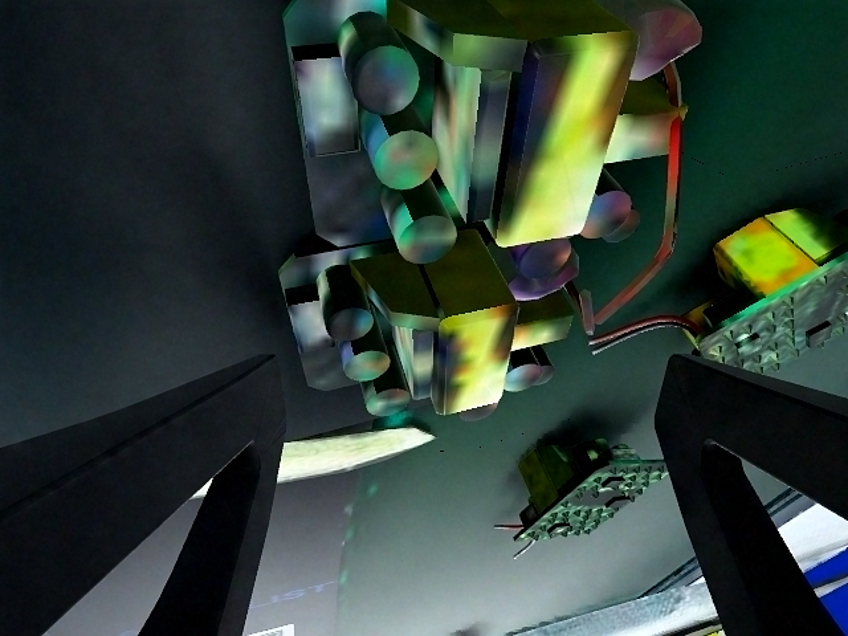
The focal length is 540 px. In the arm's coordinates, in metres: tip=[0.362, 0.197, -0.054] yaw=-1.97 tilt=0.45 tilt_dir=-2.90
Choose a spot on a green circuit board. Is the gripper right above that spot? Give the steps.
Green circuit board: at (595, 480)
Spot straight below the gripper: (438, 310)
Offset right in the picture ≈ 0.045 m
Offset up in the picture ≈ -0.073 m
Picture right, in the arm's axes = (cos(yaw), sin(yaw)) = (cos(-1.97), sin(-1.97)) = (-0.389, -0.921)
Picture up, in the arm's axes = (-sin(yaw), cos(yaw)) = (0.921, -0.389)
Move = offset right · picture right + offset up · picture up = 0.045 · (-0.389, -0.921) + (-0.073) · (0.921, -0.389) = (-0.085, -0.013) m
Goal = tip + move = (0.362, 0.197) + (-0.085, -0.013) = (0.277, 0.184) m
Distance to move = √((-0.085)² + (-0.013)²) = 0.086 m
Lined up (within 0.02 m)? 0.086 ≥ 0.02, so no
